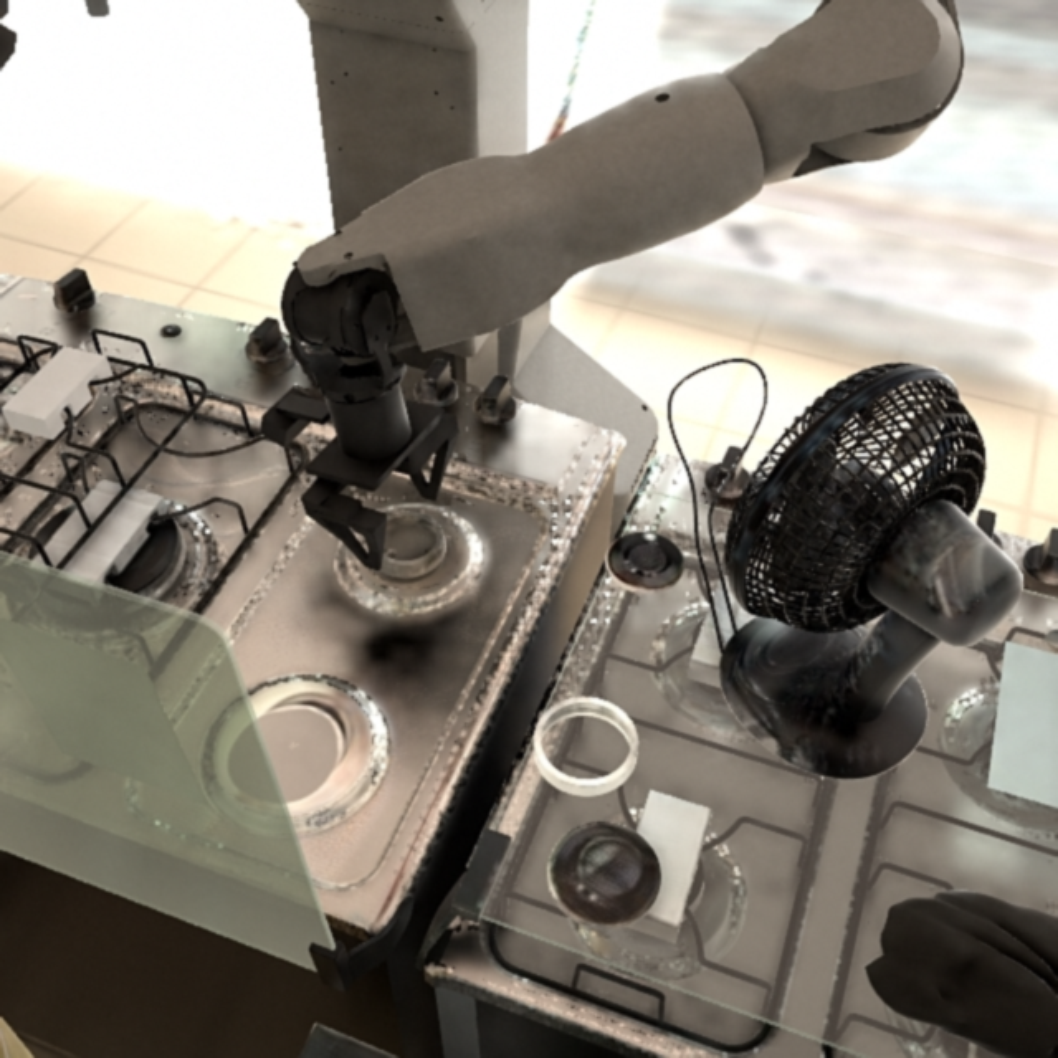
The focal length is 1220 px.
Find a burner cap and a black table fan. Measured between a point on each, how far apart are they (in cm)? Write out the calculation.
Burner cap: pixel (604, 862), depth ≈ 79.7 cm
Black table fan: pixel (900, 549), depth ≈ 72.9 cm
Offset across the image ≈ 26.9 cm
Depth offset = 79.7 - 72.9 = 6.8 cm
Total distance = √(offset across the image² + depth offset²) = √(26.9² + 6.8²) = 27.7 cm
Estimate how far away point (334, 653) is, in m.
0.983
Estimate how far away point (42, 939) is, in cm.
116.3
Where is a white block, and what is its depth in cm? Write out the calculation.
Location: (106, 544)
Edges: (101, 523), (135, 551)
Apparent span = √((135 - 101)² + (551 - 523)²) = 44 px
Physical span ≈ 3.7 cm
Distance from the camera = focal length × physical span / apparent span = 1220 × 3.7 / 44 = 102.6 cm
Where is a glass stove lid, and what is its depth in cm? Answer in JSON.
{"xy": [164, 766], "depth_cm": 62.8}
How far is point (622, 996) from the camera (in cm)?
79.9
